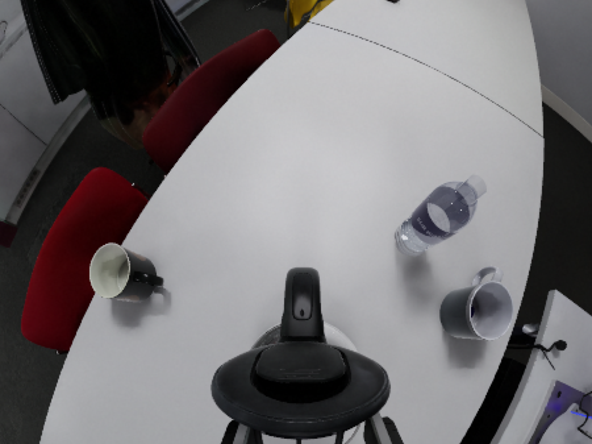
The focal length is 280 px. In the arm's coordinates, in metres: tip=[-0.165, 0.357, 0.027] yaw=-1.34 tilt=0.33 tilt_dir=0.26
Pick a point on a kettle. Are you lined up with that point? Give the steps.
Kettle: at (296, 376)
Spot straight below the gripper: (309, 409)
Offset right in the image ~ -0.007 m
Offset up in the image ~ 0.026 m
Image right, in the arm's axes = (cos(yaw), sin(yaw)) = (cos(-1.34), sin(-1.34)) = (0.229, -0.973)
Image up, in the arm's axes = (-sin(yaw), cos(yaw)) = (0.973, 0.229)
Move = offset right * image right + offset up * image up = -0.007 * (0.229, -0.973) + 0.026 * (0.973, 0.229) = (0.024, 0.013) m
Target = tip + move = (-0.165, 0.357) + (0.024, 0.013) = (-0.141, 0.370) m
Length of the move = sqrt(0.024**2 + 0.013**2) = 0.027 m
Lined up (within 0.02 m)? 0.027 >= 0.02, so no
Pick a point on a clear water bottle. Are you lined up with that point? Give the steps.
Clear water bottle: at (455, 195)
Spot straight below the gripper: (309, 409)
Offset right in the image ~ 0.163 m
Offset up in the image ~ 0.178 m
Image right, in the arm's axes = (cos(yaw), sin(yaw)) = (cos(-1.34), sin(-1.34)) = (0.229, -0.973)
Image up, in the arm's axes = (-sin(yaw), cos(yaw)) = (0.973, 0.229)
Move = offset right * image right + offset up * image up = 0.163 * (0.229, -0.973) + 0.178 * (0.973, 0.229) = (0.211, -0.118) m
Target = tip + move = (-0.165, 0.357) + (0.211, -0.118) = (0.046, 0.239) m
Length of the move = sqrt(0.211**2 + (-0.118)**2) = 0.242 m
Lined up (within 0.02 m)? 0.242 >= 0.02, so no
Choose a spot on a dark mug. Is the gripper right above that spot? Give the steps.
Dark mug: at (140, 276)
Spot straight below the gripper: (309, 409)
Offset right in the image ~ -0.252 m
Offset up in the image ~ 0.105 m
Image right, in the arm's axes = (cos(yaw), sin(yaw)) = (cos(-1.34), sin(-1.34)) = (0.229, -0.973)
Image up, in the arm's axes = (-sin(yaw), cos(yaw)) = (0.973, 0.229)
Move = offset right * image right + offset up * image up = -0.252 * (0.229, -0.973) + 0.105 * (0.973, 0.229) = (0.044, 0.269) m
Target = tip + move = (-0.165, 0.357) + (0.044, 0.269) = (-0.121, 0.626) m
Length of the move = sqrt(0.044**2 + 0.269**2) = 0.273 m
Lined up (within 0.02 m)? 0.273 >= 0.02, so no
